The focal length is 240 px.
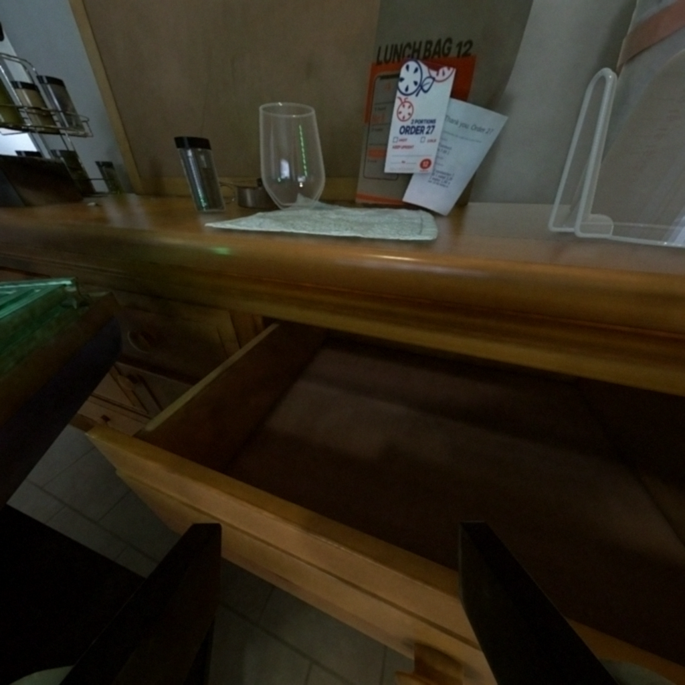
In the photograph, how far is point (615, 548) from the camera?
0.743 feet

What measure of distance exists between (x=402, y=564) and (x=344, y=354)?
38.6 centimetres

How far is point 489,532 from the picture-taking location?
0.190ft

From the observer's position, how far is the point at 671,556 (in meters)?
0.221

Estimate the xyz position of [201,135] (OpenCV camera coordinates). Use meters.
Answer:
(-0.333, -0.487, 0.558)

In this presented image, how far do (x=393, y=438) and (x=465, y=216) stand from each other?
0.322 metres

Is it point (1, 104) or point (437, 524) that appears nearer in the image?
point (437, 524)

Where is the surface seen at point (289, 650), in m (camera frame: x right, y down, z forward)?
(-0.125, 0.726, 0.559)

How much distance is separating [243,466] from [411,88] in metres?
0.531

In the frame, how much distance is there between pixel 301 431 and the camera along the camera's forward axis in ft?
1.097

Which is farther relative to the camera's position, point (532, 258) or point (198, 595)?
point (532, 258)

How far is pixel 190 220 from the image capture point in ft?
0.975

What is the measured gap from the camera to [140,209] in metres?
0.407

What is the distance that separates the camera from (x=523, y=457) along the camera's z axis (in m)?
0.303

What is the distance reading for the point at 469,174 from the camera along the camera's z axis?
31.2 centimetres

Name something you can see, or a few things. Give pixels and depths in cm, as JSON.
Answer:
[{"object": "dark box", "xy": [24, 186], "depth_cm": 43.3}, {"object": "cylindrical container", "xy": [208, 197], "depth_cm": 35.1}, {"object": "stemless wine glass", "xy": [296, 158], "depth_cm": 29.7}, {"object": "wire spice rack", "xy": [13, 128], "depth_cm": 52.4}, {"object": "white paper slip", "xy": [471, 120], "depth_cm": 30.6}, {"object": "cloth towel", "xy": [419, 221], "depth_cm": 26.5}]

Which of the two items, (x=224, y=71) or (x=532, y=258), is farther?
(x=224, y=71)

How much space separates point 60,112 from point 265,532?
0.951m
